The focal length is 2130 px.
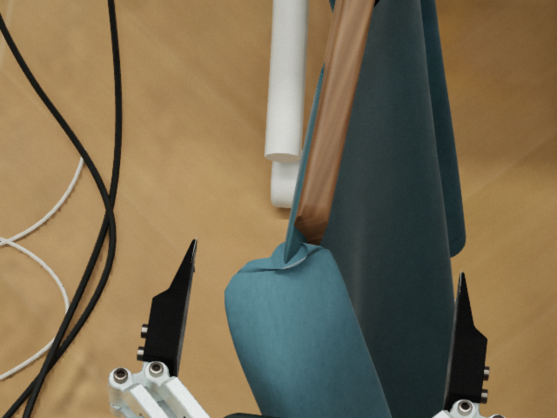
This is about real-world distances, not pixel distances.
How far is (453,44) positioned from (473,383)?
1.367m

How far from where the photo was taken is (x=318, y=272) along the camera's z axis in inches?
32.32

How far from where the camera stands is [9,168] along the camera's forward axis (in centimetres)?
206.5

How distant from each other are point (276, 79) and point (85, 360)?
0.311 meters

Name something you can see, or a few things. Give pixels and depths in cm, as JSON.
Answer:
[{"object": "brown hanger", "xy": [331, 103], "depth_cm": 80.6}]

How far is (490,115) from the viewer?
2.085 m

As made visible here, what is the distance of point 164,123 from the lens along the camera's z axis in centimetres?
209.0

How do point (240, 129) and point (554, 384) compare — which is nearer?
point (554, 384)

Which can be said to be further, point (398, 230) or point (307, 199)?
point (398, 230)

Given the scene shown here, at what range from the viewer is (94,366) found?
194.2 cm

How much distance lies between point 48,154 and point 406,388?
3.311 feet

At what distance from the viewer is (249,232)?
6.616ft

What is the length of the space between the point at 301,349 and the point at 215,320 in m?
1.153

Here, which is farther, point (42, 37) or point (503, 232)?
point (42, 37)

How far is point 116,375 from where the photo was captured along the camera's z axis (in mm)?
780

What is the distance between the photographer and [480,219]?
2018mm

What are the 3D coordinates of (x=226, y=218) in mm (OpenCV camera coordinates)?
(-49, 9, 2027)

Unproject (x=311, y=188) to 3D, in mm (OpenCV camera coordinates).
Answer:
(12, -8, 806)
